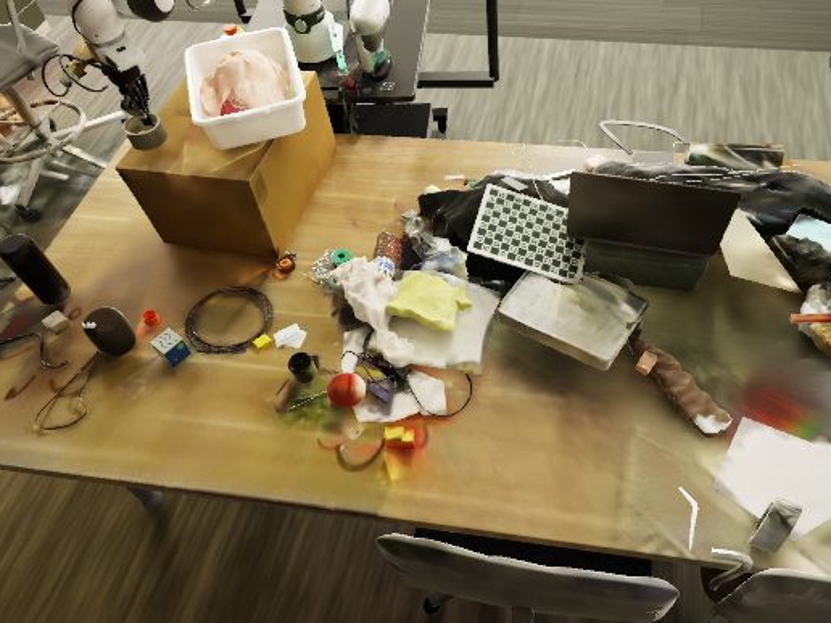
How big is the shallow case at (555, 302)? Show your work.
Physical size ≈ 28.9 cm
Opposite edges: (515, 284), (628, 336)
Size in pixels = √((628 − 515)² + (336 − 284)²) = 124 px
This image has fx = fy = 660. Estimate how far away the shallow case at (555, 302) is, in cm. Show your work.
Depth = focal length × physical size / size in pixels = 660 × 28.9 / 124 = 153.8 cm
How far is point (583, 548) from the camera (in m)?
1.299
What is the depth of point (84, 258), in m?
1.821
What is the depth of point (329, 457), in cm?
142.7
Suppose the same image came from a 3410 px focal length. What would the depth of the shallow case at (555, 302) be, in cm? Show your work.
Depth = focal length × physical size / size in pixels = 3410 × 28.9 / 124 = 794.8 cm
